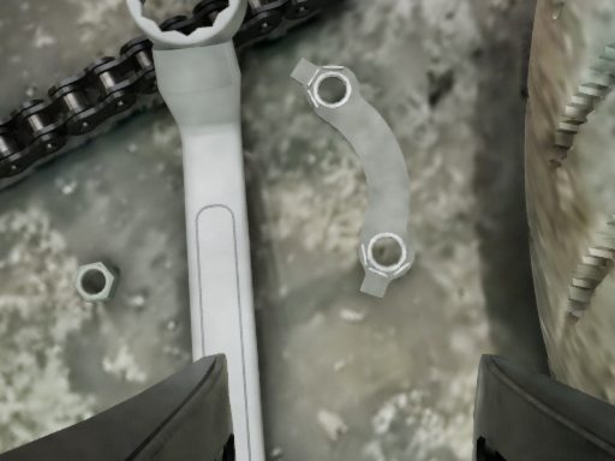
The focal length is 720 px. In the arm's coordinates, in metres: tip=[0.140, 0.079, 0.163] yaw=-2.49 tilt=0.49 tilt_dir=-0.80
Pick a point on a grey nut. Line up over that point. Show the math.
Grey nut: at (91, 268)
Where the gripper would land: (351, 345)
Error right in the image ≈ -0.096 m
Error up in the image ≈ 0.029 m
Image right, in the arm's axes = (cos(yaw), sin(yaw)) = (cos(-2.49), sin(-2.49)) = (-0.795, -0.606)
Image up, in the arm's axes = (-sin(yaw), cos(yaw)) = (0.606, -0.795)
Move = error right * image right + error up * image up = -0.096 * (-0.795, -0.606) + 0.029 * (0.606, -0.795) = (0.094, 0.035) m
Goal = tip + move = (0.140, 0.079) + (0.094, 0.035) = (0.234, 0.114) m
Length of the move = sqrt(0.094^2 + 0.035^2) = 0.100 m
Lined up already (within 0.02 m)? 0.100 >= 0.02, so no
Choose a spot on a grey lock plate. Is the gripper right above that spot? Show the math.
Grey lock plate: at (374, 130)
Where the gripper would land: (351, 345)
Error right in the image ≈ 0.009 m
Error up in the image ≈ 0.081 m
Image right, in the arm's axes = (cos(yaw), sin(yaw)) = (cos(-2.49), sin(-2.49)) = (-0.795, -0.606)
Image up, in the arm's axes = (-sin(yaw), cos(yaw)) = (0.606, -0.795)
Move = error right * image right + error up * image up = 0.009 * (-0.795, -0.606) + 0.081 * (0.606, -0.795) = (0.042, -0.070) m
Goal = tip + move = (0.140, 0.079) + (0.042, -0.070) = (0.182, 0.009) m
Length of the move = sqrt(0.042^2 + (-0.070)^2) = 0.082 m
Lined up (within 0.02 m)? 0.082 >= 0.02, so no
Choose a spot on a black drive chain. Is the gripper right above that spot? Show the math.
Black drive chain: at (75, 101)
Where the gripper would land: (351, 345)
Error right in the image ≈ -0.104 m
Error up in the image ≈ 0.092 m
Image right, in the arm's axes = (cos(yaw), sin(yaw)) = (cos(-2.49), sin(-2.49)) = (-0.795, -0.606)
Image up, in the arm's axes = (-sin(yaw), cos(yaw)) = (0.606, -0.795)
Move = error right * image right + error up * image up = -0.104 * (-0.795, -0.606) + 0.092 * (0.606, -0.795) = (0.138, -0.010) m
Goal = tip + move = (0.140, 0.079) + (0.138, -0.010) = (0.278, 0.069) m
Length of the move = sqrt(0.138^2 + (-0.010)^2) = 0.138 m
Lined up (within 0.02 m)? 0.138 >= 0.02, so no
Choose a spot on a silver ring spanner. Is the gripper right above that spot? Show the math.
Silver ring spanner: at (218, 183)
Where the gripper would land: (351, 345)
Error right in the image ≈ -0.049 m
Error up in the image ≈ 0.060 m
Image right, in the arm's axes = (cos(yaw), sin(yaw)) = (cos(-2.49), sin(-2.49)) = (-0.795, -0.606)
Image up, in the arm's axes = (-sin(yaw), cos(yaw)) = (0.606, -0.795)
Move = error right * image right + error up * image up = -0.049 * (-0.795, -0.606) + 0.060 * (0.606, -0.795) = (0.075, -0.018) m
Goal = tip + move = (0.140, 0.079) + (0.075, -0.018) = (0.215, 0.061) m
Length of the move = sqrt(0.075^2 + (-0.018)^2) = 0.077 m
Lined up (within 0.02 m)? 0.077 >= 0.02, so no
